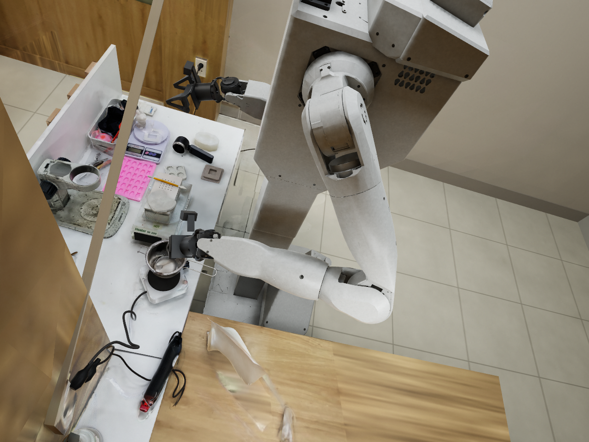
I'm wondering how far the lilac kitchen scale seen at (141, 151) is from the steel pot seen at (159, 253). Report lengths in centimetres. Digits only.
51.5

Which has the larger depth value, the black cloth seen at (112, 123) or the spot at (237, 291)?
spot at (237, 291)

Guess how far the spot at (297, 316) is from the lens. Report lengths in centimetres. Digits only.
175.0

